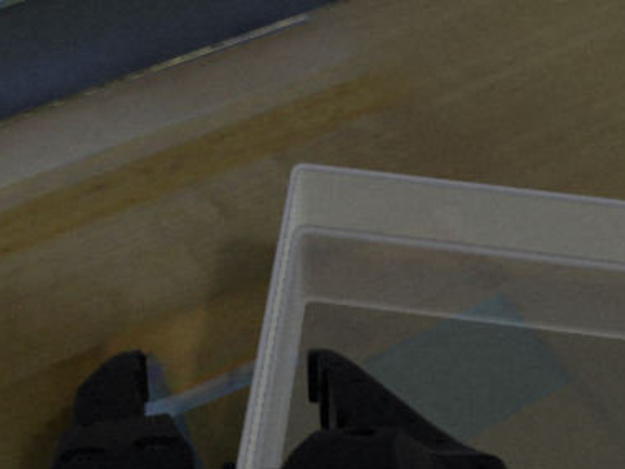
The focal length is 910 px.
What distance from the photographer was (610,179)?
31.5 cm

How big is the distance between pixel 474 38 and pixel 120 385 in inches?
9.34

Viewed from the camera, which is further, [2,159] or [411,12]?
[411,12]

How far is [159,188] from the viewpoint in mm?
304

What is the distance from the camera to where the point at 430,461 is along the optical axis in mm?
131

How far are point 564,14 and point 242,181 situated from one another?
0.159 m

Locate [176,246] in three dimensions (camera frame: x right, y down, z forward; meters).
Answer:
(-0.044, 0.004, 0.289)

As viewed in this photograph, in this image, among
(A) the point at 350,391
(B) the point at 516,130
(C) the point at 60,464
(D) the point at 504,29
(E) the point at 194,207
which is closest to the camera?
(C) the point at 60,464

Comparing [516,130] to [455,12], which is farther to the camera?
[455,12]

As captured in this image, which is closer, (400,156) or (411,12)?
(400,156)

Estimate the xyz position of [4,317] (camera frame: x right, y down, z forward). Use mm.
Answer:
(-93, 25, 268)

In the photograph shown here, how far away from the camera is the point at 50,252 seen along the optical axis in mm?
285

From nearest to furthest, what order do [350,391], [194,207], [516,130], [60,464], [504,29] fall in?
[60,464], [350,391], [194,207], [516,130], [504,29]

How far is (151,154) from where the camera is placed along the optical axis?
314 millimetres

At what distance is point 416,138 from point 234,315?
3.89 inches

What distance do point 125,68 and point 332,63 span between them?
3.09 inches

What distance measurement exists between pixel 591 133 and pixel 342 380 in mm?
189

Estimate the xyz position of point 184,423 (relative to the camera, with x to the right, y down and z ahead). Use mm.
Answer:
(-35, 52, 249)

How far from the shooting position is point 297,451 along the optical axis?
0.124m

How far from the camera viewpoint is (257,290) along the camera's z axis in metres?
0.279

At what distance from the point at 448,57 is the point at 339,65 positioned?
1.68 inches

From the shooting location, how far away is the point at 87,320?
26.9 cm

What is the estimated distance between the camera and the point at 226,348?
0.265m
